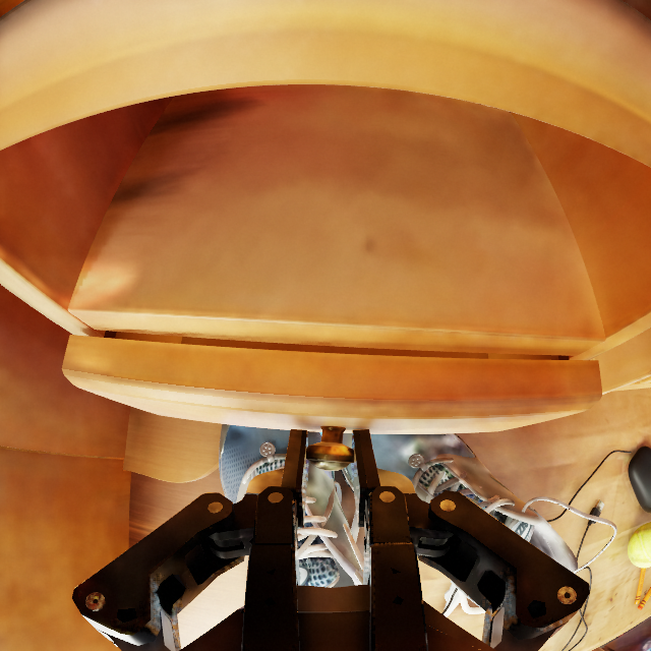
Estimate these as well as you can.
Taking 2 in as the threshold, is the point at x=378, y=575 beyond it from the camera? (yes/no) Yes.
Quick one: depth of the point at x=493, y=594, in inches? 2.7 in.
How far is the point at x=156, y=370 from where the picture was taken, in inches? 3.9 in.
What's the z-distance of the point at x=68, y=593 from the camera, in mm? 154 mm.
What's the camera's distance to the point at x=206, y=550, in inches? 3.6 in.
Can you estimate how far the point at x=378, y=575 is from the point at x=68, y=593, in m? 0.294 m.
